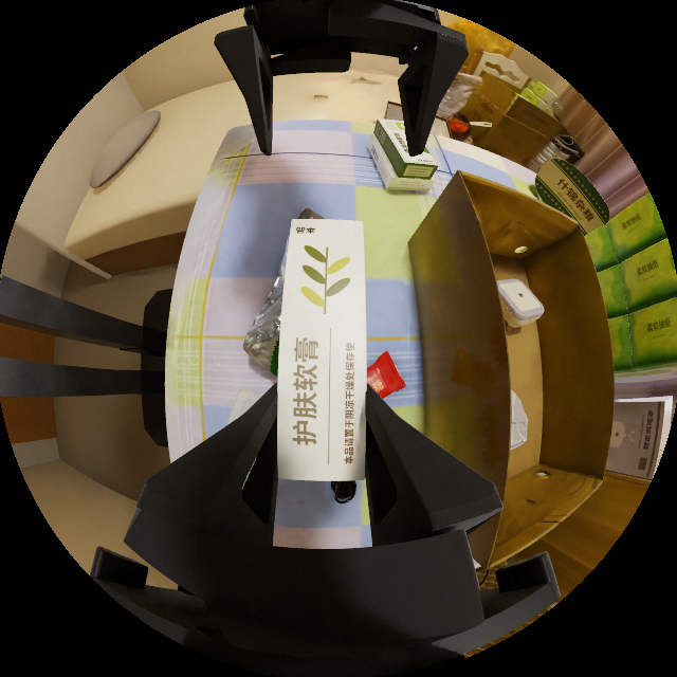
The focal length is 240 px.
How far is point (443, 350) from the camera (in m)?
0.208
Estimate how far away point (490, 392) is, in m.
0.140
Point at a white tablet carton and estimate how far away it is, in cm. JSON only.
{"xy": [405, 185], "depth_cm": 27.9}
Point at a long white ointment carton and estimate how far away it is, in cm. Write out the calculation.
Pixel: (326, 408)
Edge pixels: (279, 350), (367, 350)
Size in pixels = 367 - 279 = 88 px
Physical size ≈ 3.7 cm
Distance = focal length · physical size / size in pixels = 240 · 3.7 / 88 = 10.1 cm
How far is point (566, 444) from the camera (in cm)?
19.5
